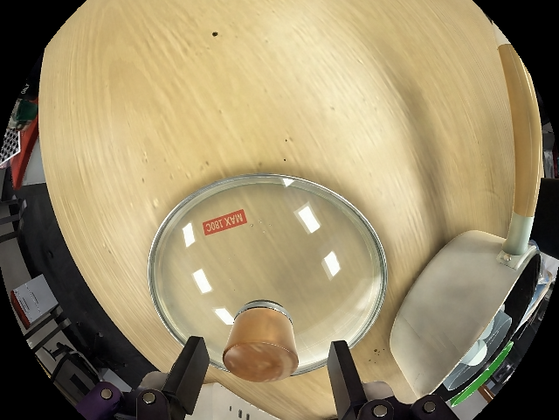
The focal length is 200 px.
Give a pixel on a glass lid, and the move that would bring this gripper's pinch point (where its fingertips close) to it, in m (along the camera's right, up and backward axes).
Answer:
[220,266], offset (-0.025, 0.041, -0.014)

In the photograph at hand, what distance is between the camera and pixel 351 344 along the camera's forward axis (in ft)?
0.419

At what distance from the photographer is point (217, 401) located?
0.122 meters

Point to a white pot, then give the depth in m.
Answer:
(479, 261), 0.081 m

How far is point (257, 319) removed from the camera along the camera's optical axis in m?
0.083

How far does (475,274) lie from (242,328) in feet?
0.480

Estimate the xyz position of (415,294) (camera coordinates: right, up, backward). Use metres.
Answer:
(0.105, -0.065, -0.117)

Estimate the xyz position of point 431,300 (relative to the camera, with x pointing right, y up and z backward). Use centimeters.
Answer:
(10.7, -6.4, -9.9)

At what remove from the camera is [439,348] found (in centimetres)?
7.1

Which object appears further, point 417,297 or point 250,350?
point 417,297

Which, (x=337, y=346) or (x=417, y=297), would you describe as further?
(x=417, y=297)

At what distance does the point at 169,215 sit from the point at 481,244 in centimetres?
22.0

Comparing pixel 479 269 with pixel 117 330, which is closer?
pixel 479 269

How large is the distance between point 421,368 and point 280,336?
0.112 metres

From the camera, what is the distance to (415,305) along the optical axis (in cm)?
11.1

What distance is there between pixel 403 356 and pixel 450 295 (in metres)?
0.064

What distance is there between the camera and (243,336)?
0.072 meters

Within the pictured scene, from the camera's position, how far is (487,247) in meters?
0.084

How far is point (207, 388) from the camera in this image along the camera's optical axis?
132 millimetres
